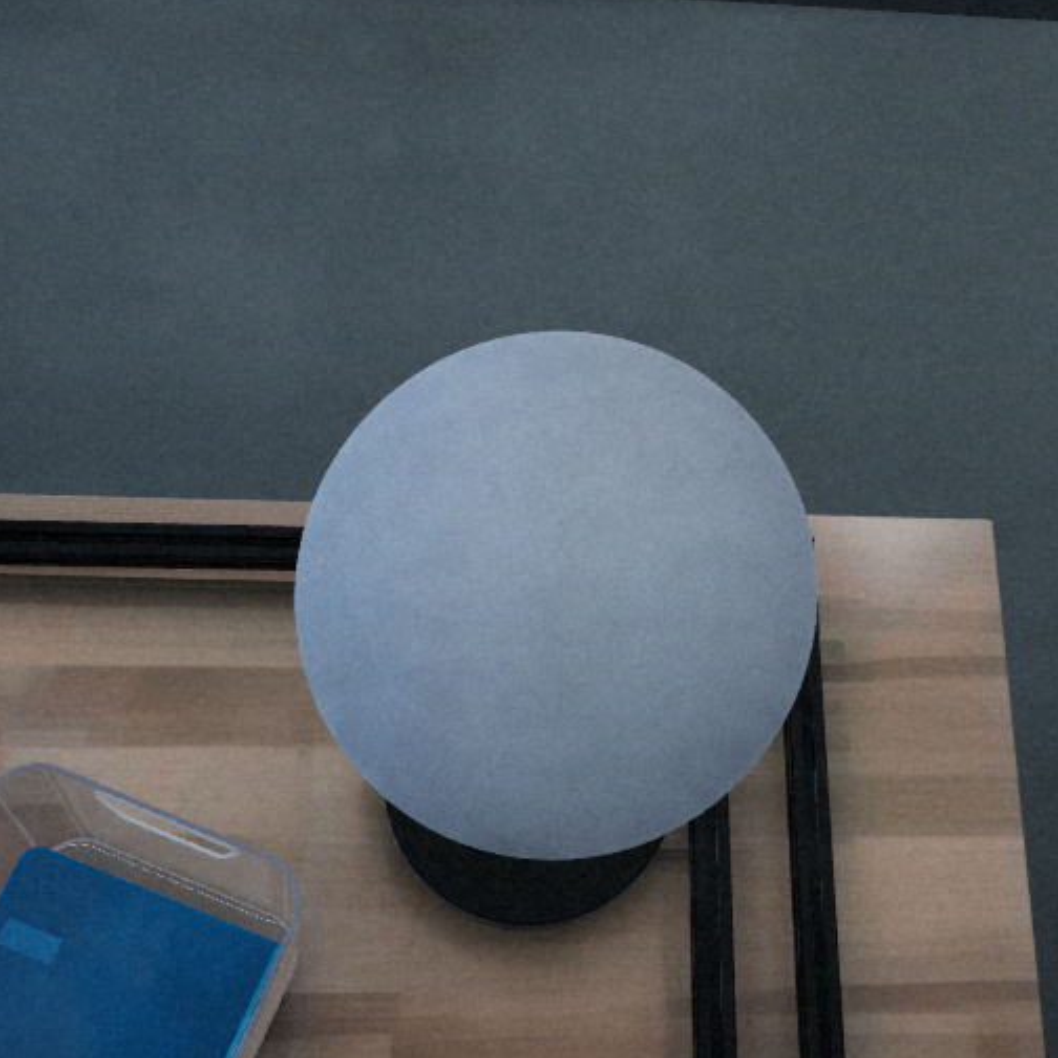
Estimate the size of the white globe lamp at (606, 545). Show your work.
Real span ≈ 18.1 cm
Opposite edges: (367, 780), (744, 410)
Apparent span = √((744 - 367)² + (780 - 410)²) = 528 px
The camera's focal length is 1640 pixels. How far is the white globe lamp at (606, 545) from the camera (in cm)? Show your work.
Depth = focal length × real span / apparent span = 1640 × 18.1 / 528 = 56.2 cm
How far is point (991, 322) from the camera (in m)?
1.942
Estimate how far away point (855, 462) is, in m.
1.831
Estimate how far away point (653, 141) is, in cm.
200.7
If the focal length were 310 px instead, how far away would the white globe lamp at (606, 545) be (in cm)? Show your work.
Depth = focal length × real span / apparent span = 310 × 18.1 / 528 = 10.6 cm
